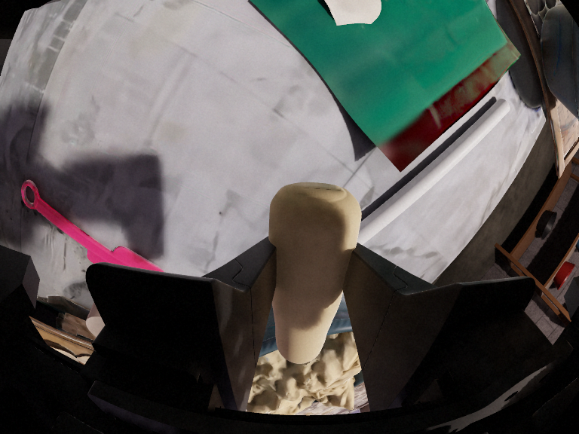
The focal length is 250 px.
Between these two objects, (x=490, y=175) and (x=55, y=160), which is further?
(x=490, y=175)

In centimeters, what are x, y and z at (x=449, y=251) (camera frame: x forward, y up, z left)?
(32.9, -5.3, -25.0)

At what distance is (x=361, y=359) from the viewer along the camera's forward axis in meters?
0.07

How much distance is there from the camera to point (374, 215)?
0.793 ft

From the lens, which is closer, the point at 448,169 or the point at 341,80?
the point at 341,80

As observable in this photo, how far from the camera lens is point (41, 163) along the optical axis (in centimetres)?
14.4

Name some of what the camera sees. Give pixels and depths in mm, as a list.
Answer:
- green mat [381, 90]: 184 mm
- white rolling pin [487, 118]: 207 mm
- pink spatula [88, 242]: 191 mm

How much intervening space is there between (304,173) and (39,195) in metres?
0.27

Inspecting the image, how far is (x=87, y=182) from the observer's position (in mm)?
169

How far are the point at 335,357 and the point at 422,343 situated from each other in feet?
0.83

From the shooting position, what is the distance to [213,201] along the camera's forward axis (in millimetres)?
209

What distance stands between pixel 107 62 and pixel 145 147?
79mm

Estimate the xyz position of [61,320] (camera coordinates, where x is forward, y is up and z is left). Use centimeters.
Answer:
(18.4, -12.2, 26.7)

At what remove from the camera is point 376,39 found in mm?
162

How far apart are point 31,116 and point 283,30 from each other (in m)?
0.23

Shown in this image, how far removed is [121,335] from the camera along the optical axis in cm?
3.7

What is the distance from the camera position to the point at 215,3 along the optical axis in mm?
127

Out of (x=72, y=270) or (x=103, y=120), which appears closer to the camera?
(x=103, y=120)
